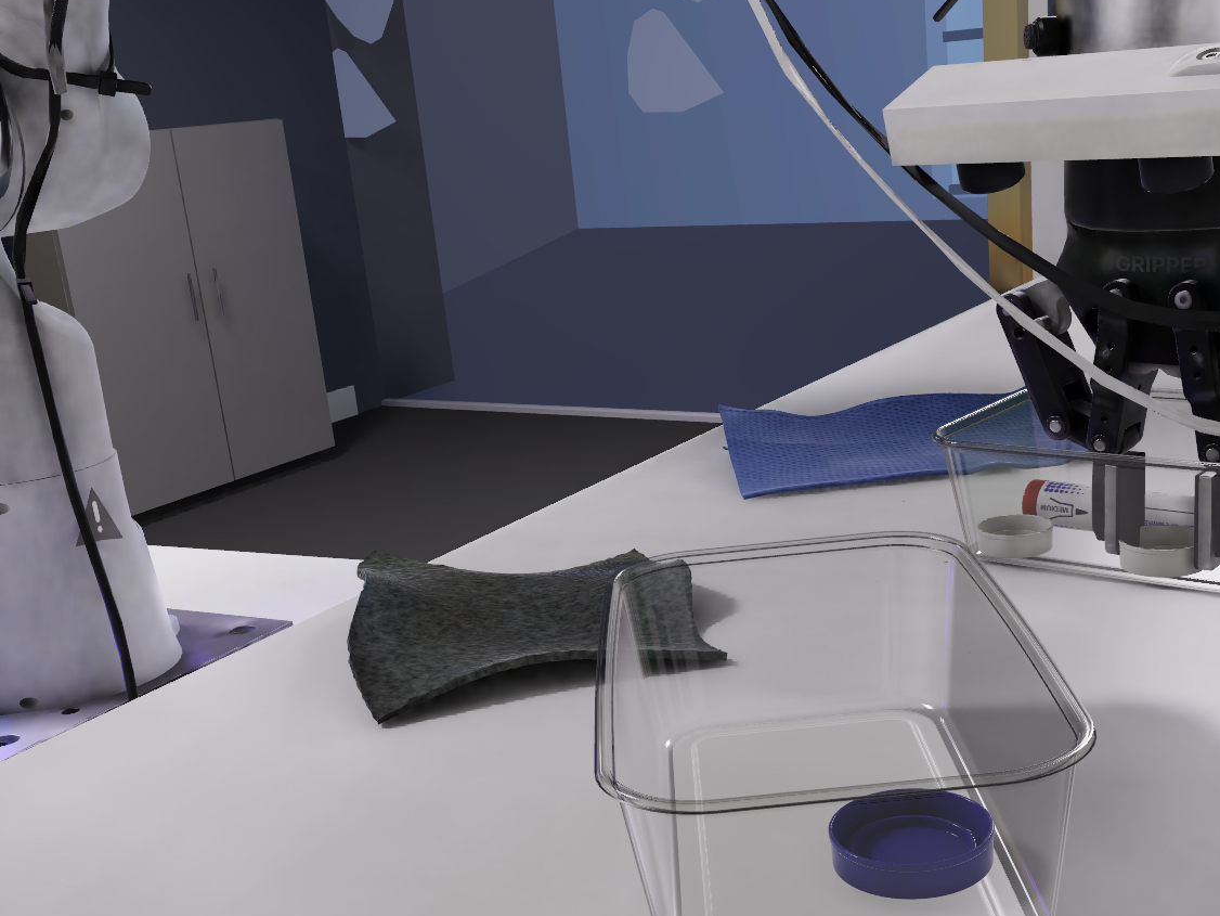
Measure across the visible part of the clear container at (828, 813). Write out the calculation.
Physical size ≈ 10.7 cm
Edges: (598, 784), (1096, 734)
Size in the image = √((1096 - 598)² + (784 - 734)²) = 501 px
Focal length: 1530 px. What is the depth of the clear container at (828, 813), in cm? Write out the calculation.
Depth = focal length × physical size / size in the image = 1530 × 10.7 / 501 = 32.7 cm
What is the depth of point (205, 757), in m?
0.50
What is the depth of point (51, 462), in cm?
90.9
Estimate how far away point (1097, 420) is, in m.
0.57
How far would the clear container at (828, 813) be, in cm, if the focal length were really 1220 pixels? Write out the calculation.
Depth = focal length × physical size / size in the image = 1220 × 10.7 / 501 = 26.1 cm
